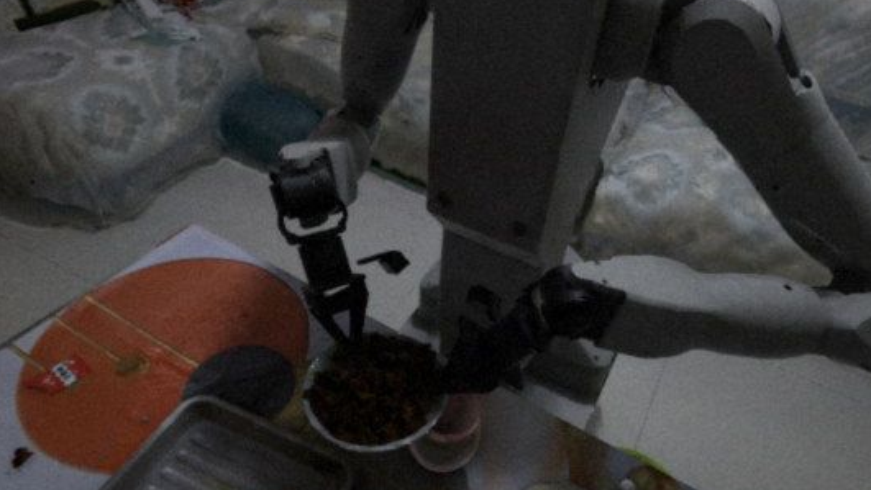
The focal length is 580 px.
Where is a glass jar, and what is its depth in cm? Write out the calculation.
Position in the image: (460, 449)
Endpoints: (416, 459), (478, 440)
Size in pixels = sqrt((478 - 416)**2 + (459 - 440)**2) = 65 px
Real size ~ 9.4 cm
Distance from the camera = focal length * real size / size in pixels = 580 * 9.4 / 65 = 83.9 cm
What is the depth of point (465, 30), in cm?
66.4
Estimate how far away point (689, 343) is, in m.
0.68
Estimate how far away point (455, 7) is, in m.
0.65
